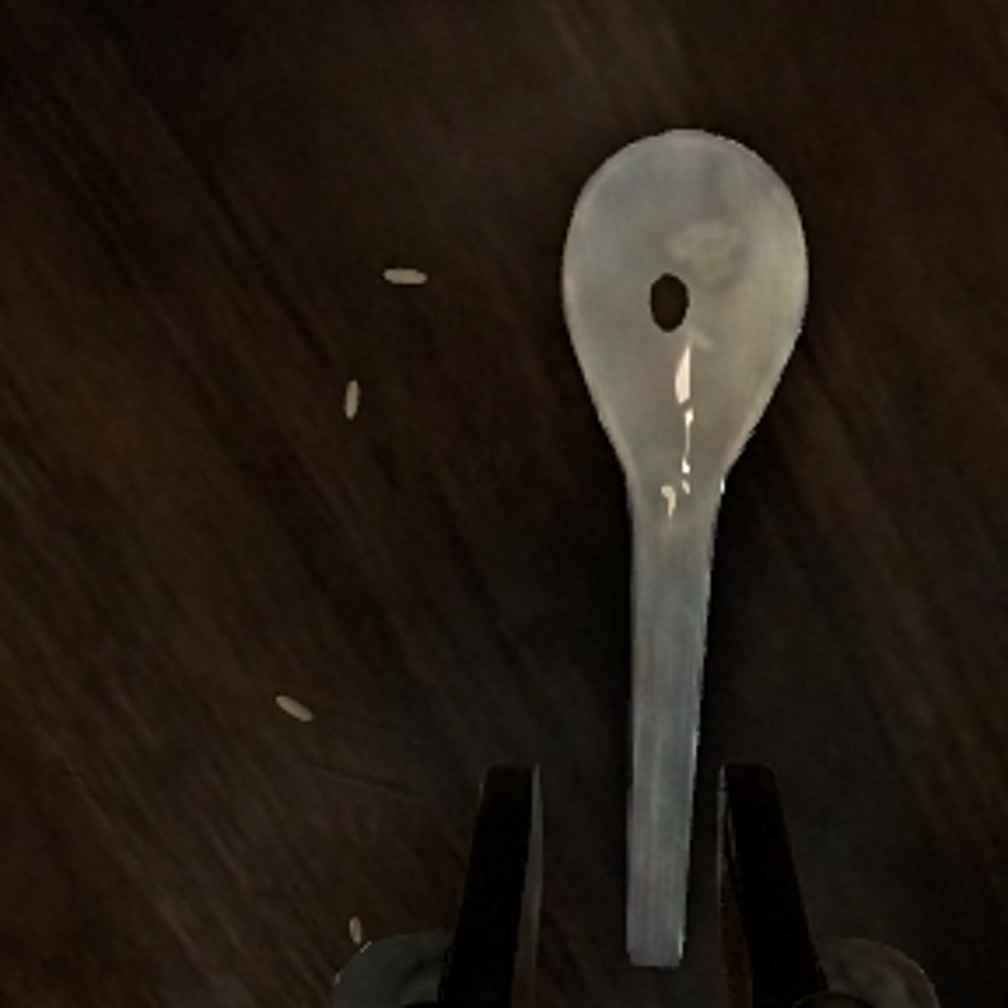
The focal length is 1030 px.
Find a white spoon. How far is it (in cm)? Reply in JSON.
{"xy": [701, 414], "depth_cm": 16.5}
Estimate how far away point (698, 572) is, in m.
0.167
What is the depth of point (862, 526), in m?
0.173
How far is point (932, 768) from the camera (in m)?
0.186
